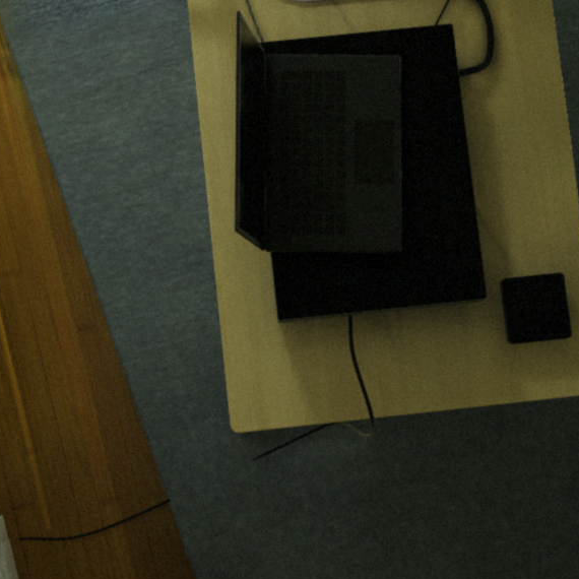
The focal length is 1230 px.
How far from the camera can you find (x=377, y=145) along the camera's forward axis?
2.07 m

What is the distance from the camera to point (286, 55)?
6.843 feet

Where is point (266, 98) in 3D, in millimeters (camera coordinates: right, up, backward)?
(-39, 326, -2079)

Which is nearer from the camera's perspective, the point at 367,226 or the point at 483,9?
the point at 367,226

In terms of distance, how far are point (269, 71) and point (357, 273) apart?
37.5 centimetres

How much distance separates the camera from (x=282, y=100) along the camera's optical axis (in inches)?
81.78

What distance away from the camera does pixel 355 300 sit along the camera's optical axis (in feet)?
6.77

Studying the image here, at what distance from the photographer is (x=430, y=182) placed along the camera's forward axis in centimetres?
208.5

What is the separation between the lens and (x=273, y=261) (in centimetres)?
206.7

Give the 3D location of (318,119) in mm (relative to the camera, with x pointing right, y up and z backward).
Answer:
(49, 289, -2075)

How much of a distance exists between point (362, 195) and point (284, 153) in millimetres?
148

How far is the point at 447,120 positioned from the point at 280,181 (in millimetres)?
306

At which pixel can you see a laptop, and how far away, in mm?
[327, 108], 2077 mm

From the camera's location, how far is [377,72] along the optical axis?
6.842ft

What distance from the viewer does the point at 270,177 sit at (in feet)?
6.78

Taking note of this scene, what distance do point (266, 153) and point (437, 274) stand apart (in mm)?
353
